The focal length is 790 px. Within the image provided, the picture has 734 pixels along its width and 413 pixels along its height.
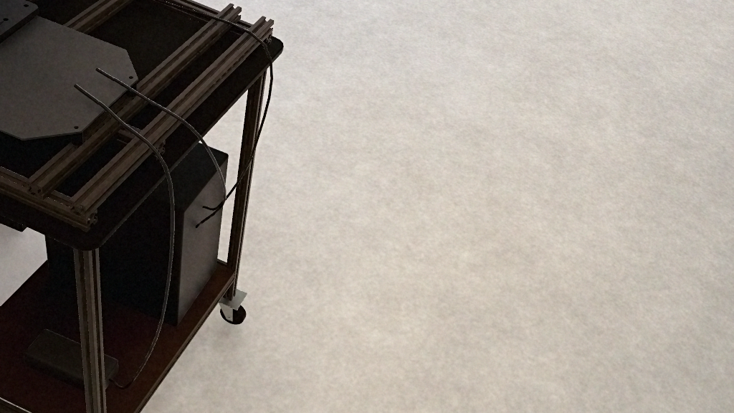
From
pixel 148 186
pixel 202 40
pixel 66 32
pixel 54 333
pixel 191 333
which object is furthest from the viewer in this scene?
pixel 191 333

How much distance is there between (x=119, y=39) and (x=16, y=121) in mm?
287

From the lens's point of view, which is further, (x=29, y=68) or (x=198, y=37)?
(x=198, y=37)

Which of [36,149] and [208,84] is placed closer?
[36,149]

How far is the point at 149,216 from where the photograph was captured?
4.069ft

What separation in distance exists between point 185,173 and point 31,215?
1.350 ft

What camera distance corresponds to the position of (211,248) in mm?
1433

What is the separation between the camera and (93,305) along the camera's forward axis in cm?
96.2

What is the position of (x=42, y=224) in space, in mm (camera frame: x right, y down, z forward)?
(-355, 19, 862)

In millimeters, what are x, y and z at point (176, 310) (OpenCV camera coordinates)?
(-333, 183, 1380)

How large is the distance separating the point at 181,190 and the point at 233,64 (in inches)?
9.74

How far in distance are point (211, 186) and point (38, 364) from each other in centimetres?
40.3

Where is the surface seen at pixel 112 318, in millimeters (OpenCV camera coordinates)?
(-453, 199, 1401)

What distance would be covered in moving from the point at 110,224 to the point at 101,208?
0.028 m

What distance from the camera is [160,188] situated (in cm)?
123.2

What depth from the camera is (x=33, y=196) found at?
0.862 meters

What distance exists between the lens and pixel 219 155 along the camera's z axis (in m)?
1.313

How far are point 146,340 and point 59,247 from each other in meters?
0.221

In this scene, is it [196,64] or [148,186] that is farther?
[196,64]

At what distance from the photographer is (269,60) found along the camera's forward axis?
116.4 cm

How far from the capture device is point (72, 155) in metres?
0.888

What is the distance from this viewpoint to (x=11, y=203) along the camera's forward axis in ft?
2.866

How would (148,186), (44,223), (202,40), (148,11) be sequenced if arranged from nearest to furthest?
(44,223), (148,186), (202,40), (148,11)
